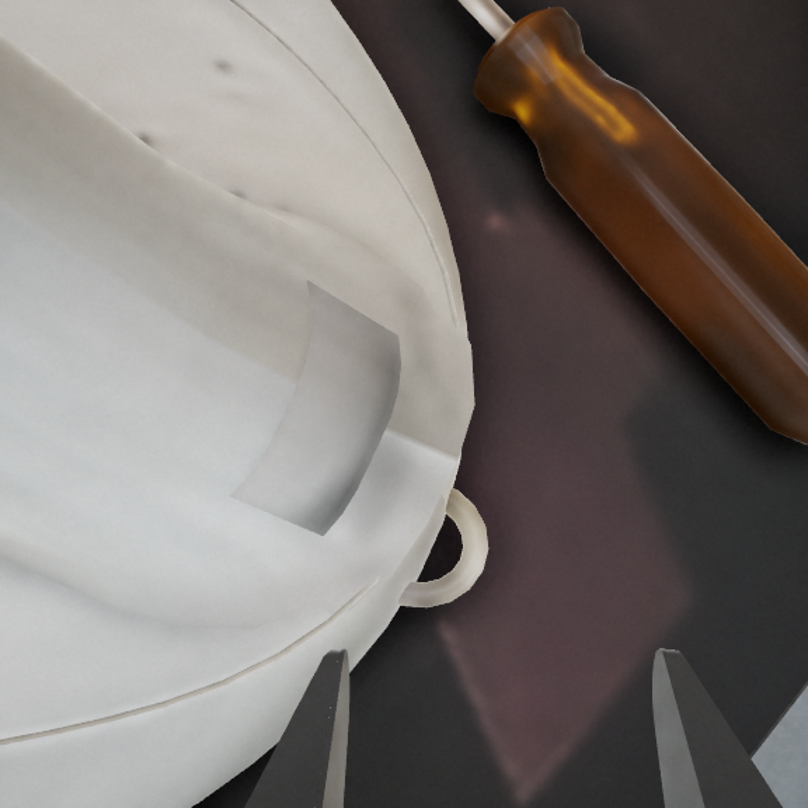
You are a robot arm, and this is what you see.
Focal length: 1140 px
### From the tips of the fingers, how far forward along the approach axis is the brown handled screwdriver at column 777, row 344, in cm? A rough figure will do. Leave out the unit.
10

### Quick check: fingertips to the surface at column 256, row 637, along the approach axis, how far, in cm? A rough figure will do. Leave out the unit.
5

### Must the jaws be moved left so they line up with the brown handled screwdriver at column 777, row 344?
No.

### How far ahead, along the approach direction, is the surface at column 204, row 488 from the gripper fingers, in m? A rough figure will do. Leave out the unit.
0.05

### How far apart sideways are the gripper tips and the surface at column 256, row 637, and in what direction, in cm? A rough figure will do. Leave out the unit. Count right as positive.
-3

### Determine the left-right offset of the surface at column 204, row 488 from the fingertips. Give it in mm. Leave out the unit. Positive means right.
-37

